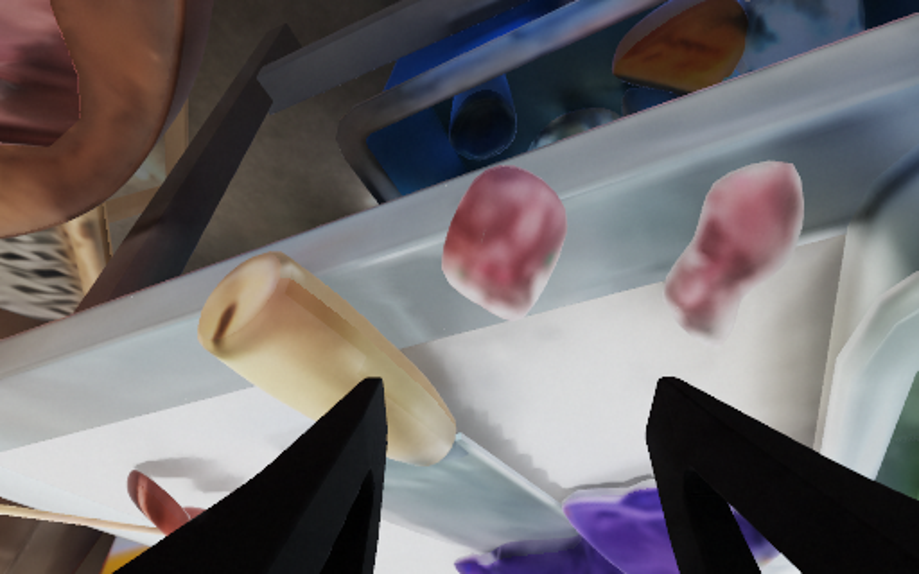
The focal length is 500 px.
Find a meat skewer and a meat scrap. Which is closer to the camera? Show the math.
Meat skewer: at (158, 501), depth ~ 22.4 cm
Meat scrap: at (525, 223), depth ~ 11.4 cm
Compare the depths: 11.4 < 22.4
Closer to the camera: meat scrap
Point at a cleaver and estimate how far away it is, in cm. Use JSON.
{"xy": [259, 313], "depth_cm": 11.5}
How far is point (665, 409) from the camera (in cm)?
8.1
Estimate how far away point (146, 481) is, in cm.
23.1
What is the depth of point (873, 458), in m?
0.117
